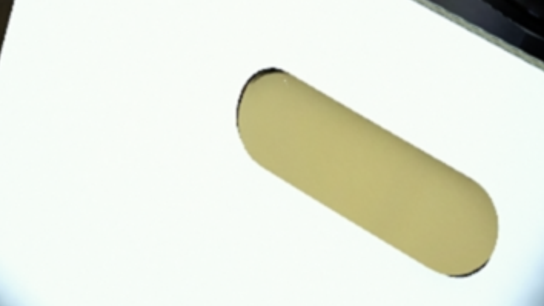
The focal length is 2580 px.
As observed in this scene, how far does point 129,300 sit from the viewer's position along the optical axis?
0.874 meters

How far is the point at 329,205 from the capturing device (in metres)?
0.813

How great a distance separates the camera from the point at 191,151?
0.847m

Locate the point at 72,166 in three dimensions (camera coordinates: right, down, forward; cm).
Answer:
(-6.8, 0.5, 88.2)

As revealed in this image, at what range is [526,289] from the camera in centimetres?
77.5

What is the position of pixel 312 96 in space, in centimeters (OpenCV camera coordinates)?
(1.3, -1.8, 81.8)

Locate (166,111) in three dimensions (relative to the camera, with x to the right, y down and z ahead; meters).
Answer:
(-0.035, -0.014, 0.852)

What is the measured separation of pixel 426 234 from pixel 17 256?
17.6 cm

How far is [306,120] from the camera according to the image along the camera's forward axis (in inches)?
32.24

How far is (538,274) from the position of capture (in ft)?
2.532

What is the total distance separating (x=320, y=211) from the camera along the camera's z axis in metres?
0.818

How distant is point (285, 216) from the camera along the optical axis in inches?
32.56

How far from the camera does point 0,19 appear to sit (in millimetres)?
937
